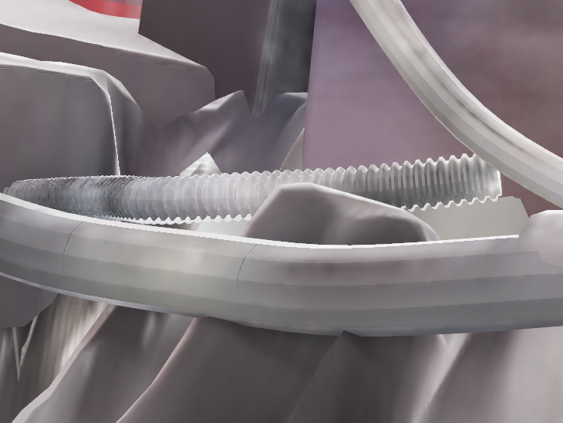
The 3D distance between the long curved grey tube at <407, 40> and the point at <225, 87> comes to 192 millimetres.
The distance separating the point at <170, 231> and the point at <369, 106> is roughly 136 millimetres.
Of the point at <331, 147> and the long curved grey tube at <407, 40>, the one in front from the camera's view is the long curved grey tube at <407, 40>.
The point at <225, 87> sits 615 millimetres from the camera.
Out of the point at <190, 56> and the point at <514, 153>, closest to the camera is the point at <514, 153>.
